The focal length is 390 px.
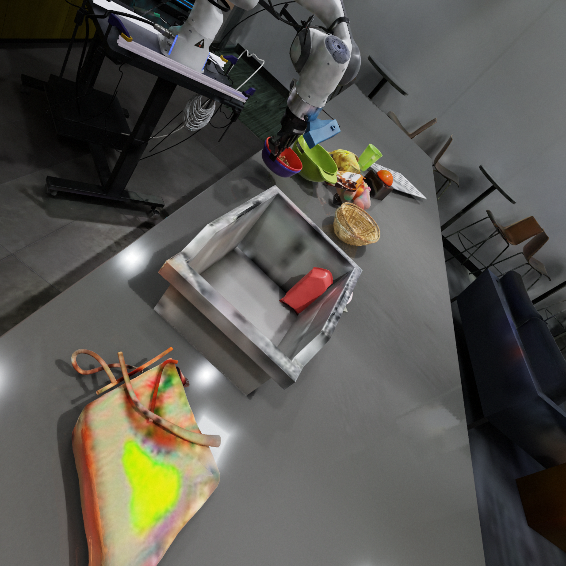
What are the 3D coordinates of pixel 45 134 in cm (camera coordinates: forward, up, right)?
(207.5, 78.6, -125.5)

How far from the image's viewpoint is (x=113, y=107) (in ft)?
7.317

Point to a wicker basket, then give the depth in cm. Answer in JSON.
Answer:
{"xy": [365, 226], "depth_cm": 143.5}

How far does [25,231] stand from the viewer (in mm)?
1664

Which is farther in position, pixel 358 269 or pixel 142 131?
pixel 142 131

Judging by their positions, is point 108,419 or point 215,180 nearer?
point 108,419

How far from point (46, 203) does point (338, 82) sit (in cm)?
151.7

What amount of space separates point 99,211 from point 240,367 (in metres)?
1.651

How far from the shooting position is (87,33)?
1.483 m

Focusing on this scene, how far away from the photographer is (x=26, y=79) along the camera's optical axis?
2071 millimetres

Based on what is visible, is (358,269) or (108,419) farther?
(358,269)

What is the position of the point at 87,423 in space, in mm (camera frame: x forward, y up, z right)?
(442, -158, -219)

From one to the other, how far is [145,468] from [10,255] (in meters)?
1.482

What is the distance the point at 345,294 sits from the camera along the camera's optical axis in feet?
2.501

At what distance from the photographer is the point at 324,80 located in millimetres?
908

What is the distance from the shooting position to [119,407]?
1.557ft

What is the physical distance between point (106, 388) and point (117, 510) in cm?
13.7

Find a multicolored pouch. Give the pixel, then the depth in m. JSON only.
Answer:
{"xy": [117, 438], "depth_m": 0.451}

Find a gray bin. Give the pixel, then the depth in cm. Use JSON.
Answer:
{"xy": [249, 286], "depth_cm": 87.2}

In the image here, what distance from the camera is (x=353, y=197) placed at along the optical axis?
1.614 metres
